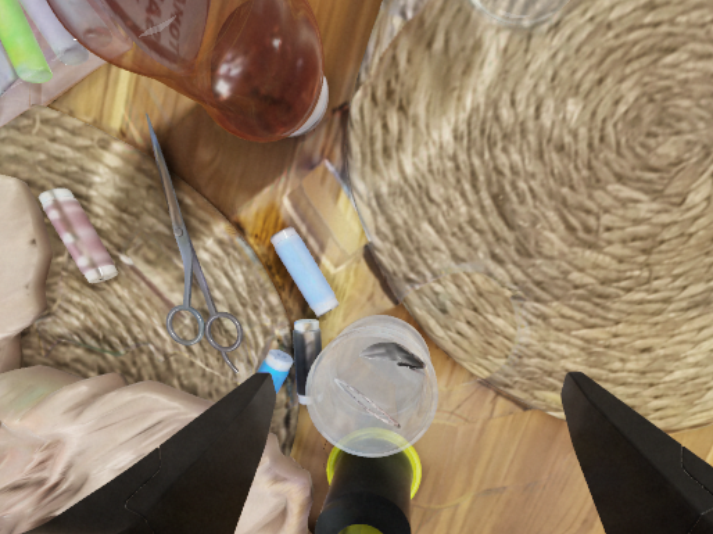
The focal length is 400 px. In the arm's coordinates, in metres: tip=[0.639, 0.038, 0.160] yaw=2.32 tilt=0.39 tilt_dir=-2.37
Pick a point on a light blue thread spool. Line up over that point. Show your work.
Light blue thread spool: pixel (312, 293)
Spot straight below the gripper: (417, 312)
Gap right in the image ≈ -0.062 m
Gap up in the image ≈ 0.013 m
Image right, in the arm's axes = (cos(yaw), sin(yaw)) = (cos(2.32), sin(2.32)) = (-0.681, 0.732)
Image up, in the arm's axes = (-sin(yaw), cos(yaw)) = (-0.732, -0.681)
Move = gap right * image right + gap up * image up = -0.062 * (-0.681, 0.732) + 0.013 * (-0.732, -0.681) = (0.033, -0.054) m
Target = tip + move = (0.639, 0.038) + (0.033, -0.054) = (0.672, -0.016) m
Length of the move = sqrt(0.033^2 + (-0.054)^2) = 0.063 m
Already lined up (within 0.02 m)? 0.063 >= 0.02, so no
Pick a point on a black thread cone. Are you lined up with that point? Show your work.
Black thread cone: pixel (378, 522)
Spot straight below the gripper: (417, 312)
Gap right in the image ≈ -0.019 m
Gap up in the image ≈ -0.098 m
Image right, in the arm's axes = (cos(yaw), sin(yaw)) = (cos(2.32), sin(2.32)) = (-0.681, 0.732)
Image up, in the arm's axes = (-sin(yaw), cos(yaw)) = (-0.732, -0.681)
Move = gap right * image right + gap up * image up = -0.019 * (-0.681, 0.732) + (-0.098) * (-0.732, -0.681) = (0.085, 0.053) m
Target = tip + move = (0.639, 0.038) + (0.085, 0.053) = (0.724, 0.091) m
Length of the move = sqrt(0.085^2 + 0.053^2) = 0.100 m
Lined up (within 0.02 m)? 0.100 >= 0.02, so no
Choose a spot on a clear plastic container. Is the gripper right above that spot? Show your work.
Clear plastic container: pixel (379, 386)
Spot straight below the gripper: (417, 312)
Gap right in the image ≈ -0.021 m
Gap up in the image ≈ -0.040 m
Image right, in the arm's axes = (cos(yaw), sin(yaw)) = (cos(2.32), sin(2.32)) = (-0.681, 0.732)
Image up, in the arm's axes = (-sin(yaw), cos(yaw)) = (-0.732, -0.681)
Move = gap right * image right + gap up * image up = -0.021 * (-0.681, 0.732) + (-0.040) * (-0.732, -0.681) = (0.044, 0.012) m
Target = tip + move = (0.639, 0.038) + (0.044, 0.012) = (0.683, 0.050) m
Length of the move = sqrt(0.044^2 + 0.012^2) = 0.046 m
Lined up (within 0.02 m)? 0.046 >= 0.02, so no
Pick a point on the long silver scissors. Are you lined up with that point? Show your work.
Long silver scissors: pixel (190, 264)
Spot straight below the gripper: (417, 312)
Gap right in the image ≈ -0.138 m
Gap up in the image ≈ 0.030 m
Image right, in the arm's axes = (cos(yaw), sin(yaw)) = (cos(2.32), sin(2.32)) = (-0.681, 0.732)
Image up, in the arm's axes = (-sin(yaw), cos(yaw)) = (-0.732, -0.681)
Move = gap right * image right + gap up * image up = -0.138 * (-0.681, 0.732) + 0.030 * (-0.732, -0.681) = (0.072, -0.121) m
Target = tip + move = (0.639, 0.038) + (0.072, -0.121) = (0.711, -0.083) m
Length of the move = sqrt(0.072^2 + (-0.121)^2) = 0.141 m
Lined up (within 0.02 m)? 0.141 >= 0.02, so no
